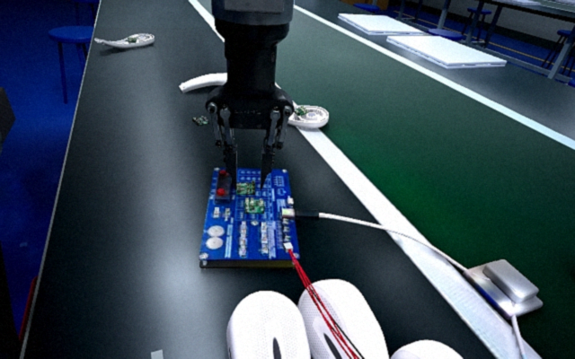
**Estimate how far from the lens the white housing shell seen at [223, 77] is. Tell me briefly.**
Approximately 29.3 inches.

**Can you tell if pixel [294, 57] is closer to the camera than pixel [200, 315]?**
Nope.

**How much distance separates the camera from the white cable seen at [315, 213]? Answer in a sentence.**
It's 15.8 inches away.

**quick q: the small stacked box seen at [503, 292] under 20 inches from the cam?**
Yep.

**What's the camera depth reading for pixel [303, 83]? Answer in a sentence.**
I'd say 33.2 inches.

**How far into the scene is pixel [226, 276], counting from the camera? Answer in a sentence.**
It's roughly 13.8 inches from the lens.

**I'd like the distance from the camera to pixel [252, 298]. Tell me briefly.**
Around 10.8 inches.

